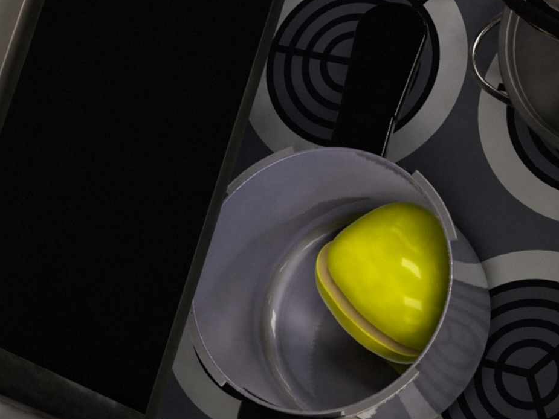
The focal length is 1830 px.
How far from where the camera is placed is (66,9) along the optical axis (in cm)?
72.9

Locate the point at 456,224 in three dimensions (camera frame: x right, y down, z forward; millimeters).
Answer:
(84, 7, 873)

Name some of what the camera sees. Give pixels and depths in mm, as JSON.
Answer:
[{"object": "silver metal pot", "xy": [474, 49], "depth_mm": 847}]

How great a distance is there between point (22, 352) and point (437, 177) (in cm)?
26.7

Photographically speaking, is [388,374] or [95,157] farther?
[388,374]

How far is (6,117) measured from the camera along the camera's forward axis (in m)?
0.724

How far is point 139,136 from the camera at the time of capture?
70.2cm

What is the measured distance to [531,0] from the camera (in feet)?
1.721

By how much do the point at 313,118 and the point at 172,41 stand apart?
21.4 cm

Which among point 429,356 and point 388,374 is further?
point 388,374

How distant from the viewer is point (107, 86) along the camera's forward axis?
0.713 metres

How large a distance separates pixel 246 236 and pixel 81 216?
166 millimetres

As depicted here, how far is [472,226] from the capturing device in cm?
87.0

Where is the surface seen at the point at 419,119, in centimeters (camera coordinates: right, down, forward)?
(6.9, -4.4, 89.5)

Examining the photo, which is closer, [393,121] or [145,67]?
[145,67]

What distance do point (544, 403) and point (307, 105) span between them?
195 millimetres

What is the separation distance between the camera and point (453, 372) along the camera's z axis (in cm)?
81.1

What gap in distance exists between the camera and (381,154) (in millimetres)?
806
